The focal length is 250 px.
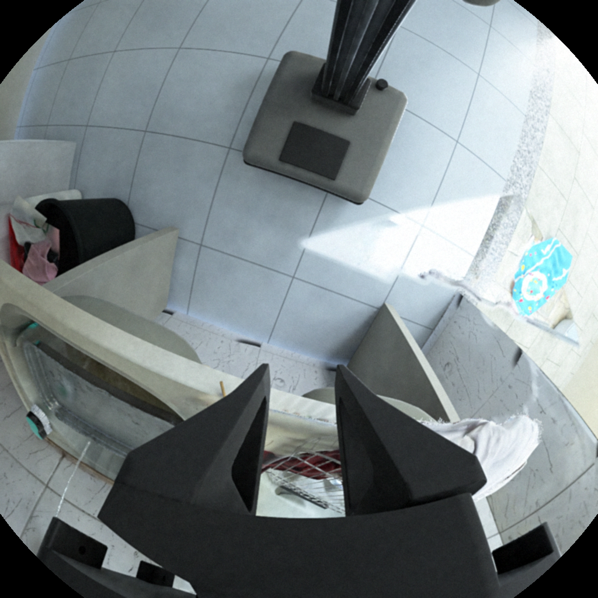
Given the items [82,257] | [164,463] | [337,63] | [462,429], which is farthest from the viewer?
[82,257]

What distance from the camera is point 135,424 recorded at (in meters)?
0.38

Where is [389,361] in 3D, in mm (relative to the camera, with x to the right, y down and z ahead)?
(360, 248, 948)

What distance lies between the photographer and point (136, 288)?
82.9cm

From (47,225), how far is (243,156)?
79.8 cm

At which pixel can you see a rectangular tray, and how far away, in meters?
[123, 411], 0.368 meters

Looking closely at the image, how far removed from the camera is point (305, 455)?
308mm

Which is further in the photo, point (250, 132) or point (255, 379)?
point (250, 132)

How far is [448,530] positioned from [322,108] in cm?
92.7

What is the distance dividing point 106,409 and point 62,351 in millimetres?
216

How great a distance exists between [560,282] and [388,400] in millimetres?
1651

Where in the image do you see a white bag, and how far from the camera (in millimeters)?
(31,219), 546 millimeters

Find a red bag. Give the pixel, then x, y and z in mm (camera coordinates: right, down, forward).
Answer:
[17, 250], at (-1244, -215, 600)

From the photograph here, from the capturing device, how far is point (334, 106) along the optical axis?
2.106 feet

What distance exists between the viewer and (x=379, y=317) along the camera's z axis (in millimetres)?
1172

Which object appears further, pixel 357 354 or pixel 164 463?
pixel 357 354

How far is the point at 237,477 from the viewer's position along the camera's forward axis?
7.6 centimetres

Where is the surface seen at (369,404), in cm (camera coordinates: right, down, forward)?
(2.1, 3.1, 6.7)

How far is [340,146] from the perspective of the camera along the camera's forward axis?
719mm

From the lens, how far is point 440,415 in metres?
0.57
